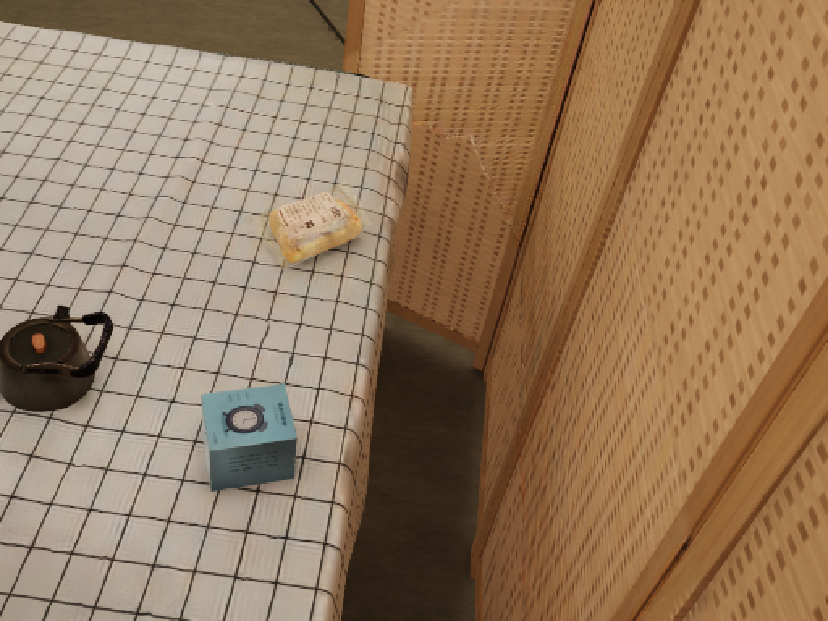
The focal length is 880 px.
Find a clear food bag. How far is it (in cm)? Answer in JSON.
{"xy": [337, 220], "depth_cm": 113.8}
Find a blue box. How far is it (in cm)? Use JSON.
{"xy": [243, 443], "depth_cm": 83.9}
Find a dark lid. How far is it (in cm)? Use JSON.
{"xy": [36, 350], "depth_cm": 90.2}
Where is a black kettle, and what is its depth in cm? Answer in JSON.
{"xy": [15, 384], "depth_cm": 89.5}
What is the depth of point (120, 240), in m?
1.118
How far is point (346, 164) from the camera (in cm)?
129.6
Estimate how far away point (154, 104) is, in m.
1.341
